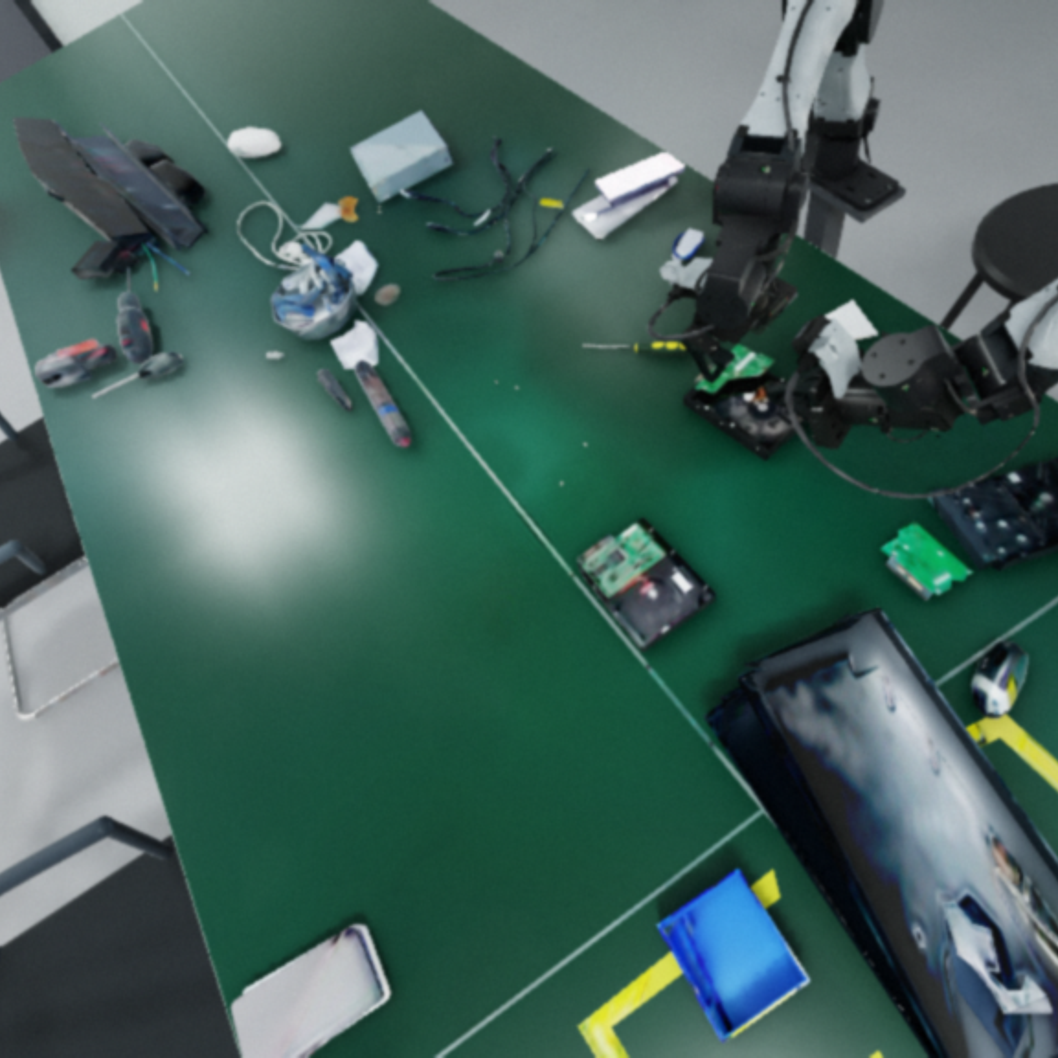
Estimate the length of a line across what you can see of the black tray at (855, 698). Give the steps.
Actual span ≈ 16.7 cm
Edges: (866, 919), (1023, 809)
Span in the image = √((1023 - 866)² + (919 - 809)²) = 192 px
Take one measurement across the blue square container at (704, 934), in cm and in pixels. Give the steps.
Actual span ≈ 9.8 cm
Edges: (688, 982), (774, 927)
Span in the image = √((774 - 688)² + (982 - 927)²) = 102 px
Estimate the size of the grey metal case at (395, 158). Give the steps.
Actual span ≈ 16.7 cm
Edges: (363, 176), (440, 135)
Span in the image = √((440 - 363)² + (176 - 135)²) = 87 px
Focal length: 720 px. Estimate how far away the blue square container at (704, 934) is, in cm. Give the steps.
Distance = focal length · actual span / span in the image = 720 · 9.8 / 102 = 69.2 cm
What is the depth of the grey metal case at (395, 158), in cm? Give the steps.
Distance = focal length · actual span / span in the image = 720 · 16.7 / 87 = 138.2 cm
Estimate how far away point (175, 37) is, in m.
1.97
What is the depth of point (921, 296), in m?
1.89
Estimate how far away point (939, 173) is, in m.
2.07
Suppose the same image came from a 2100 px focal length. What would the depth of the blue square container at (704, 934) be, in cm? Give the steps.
Distance = focal length · actual span / span in the image = 2100 · 9.8 / 102 = 201.8 cm
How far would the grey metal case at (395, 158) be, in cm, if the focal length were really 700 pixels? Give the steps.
Distance = focal length · actual span / span in the image = 700 · 16.7 / 87 = 134.4 cm
